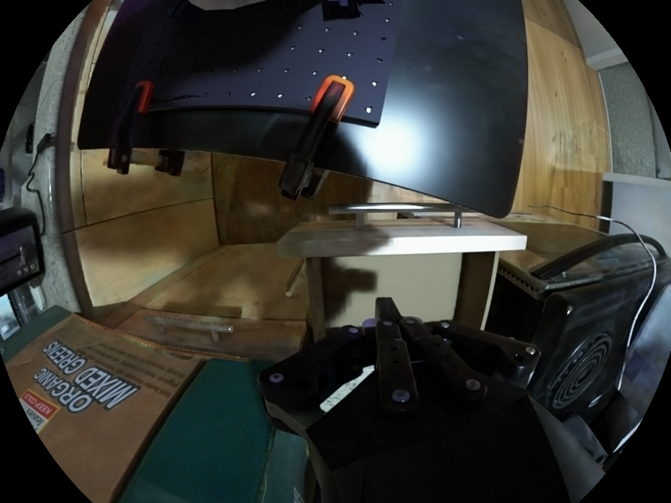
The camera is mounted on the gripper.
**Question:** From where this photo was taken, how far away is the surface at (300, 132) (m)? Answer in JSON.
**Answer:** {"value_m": 0.193}

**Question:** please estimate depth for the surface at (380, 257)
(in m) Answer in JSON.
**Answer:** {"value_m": 0.352}

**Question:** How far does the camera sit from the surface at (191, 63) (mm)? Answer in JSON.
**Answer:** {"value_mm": 159}

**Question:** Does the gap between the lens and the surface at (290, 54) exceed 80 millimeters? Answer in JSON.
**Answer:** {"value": true}

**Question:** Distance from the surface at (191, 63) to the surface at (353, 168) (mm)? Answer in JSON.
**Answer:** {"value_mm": 204}

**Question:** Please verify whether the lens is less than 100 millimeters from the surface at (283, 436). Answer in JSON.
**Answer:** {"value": false}

